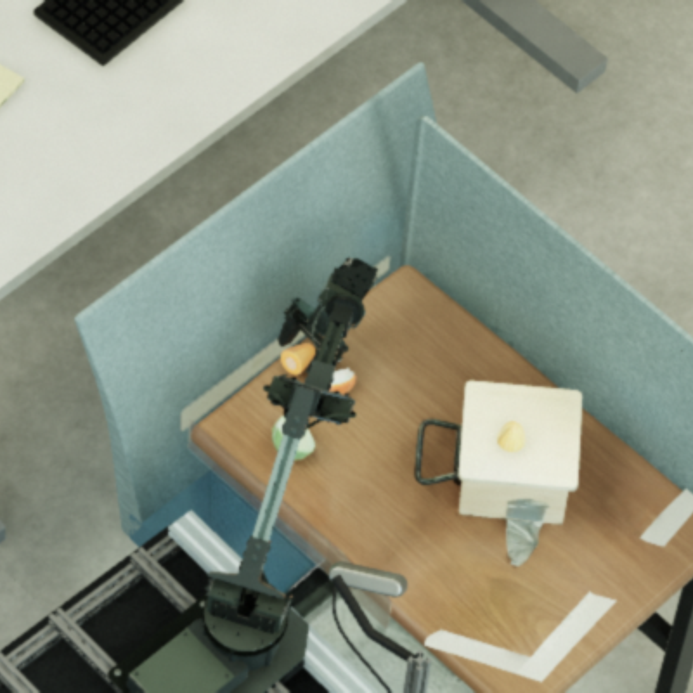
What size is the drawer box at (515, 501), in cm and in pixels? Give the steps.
Physical span ≈ 22.6 cm
Edges: (511, 564), (525, 386)
Apparent span = √((525 - 511)² + (564 - 386)²) = 179 px
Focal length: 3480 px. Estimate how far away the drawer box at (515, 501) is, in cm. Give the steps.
Depth = focal length × physical span / apparent span = 3480 × 22.6 / 179 = 439.4 cm
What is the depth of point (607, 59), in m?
5.661
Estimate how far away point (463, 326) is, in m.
4.569
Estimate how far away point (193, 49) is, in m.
4.710
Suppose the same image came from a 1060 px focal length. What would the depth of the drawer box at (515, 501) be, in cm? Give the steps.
Depth = focal length × physical span / apparent span = 1060 × 22.6 / 179 = 133.8 cm
